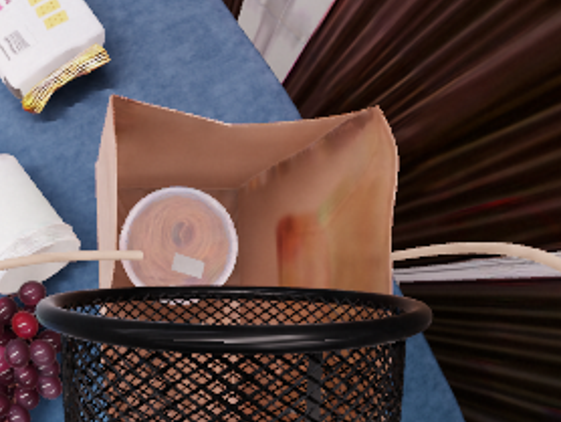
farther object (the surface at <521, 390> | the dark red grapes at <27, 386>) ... The surface at <521, 390>
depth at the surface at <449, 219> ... 0.80m
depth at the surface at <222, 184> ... 0.42m
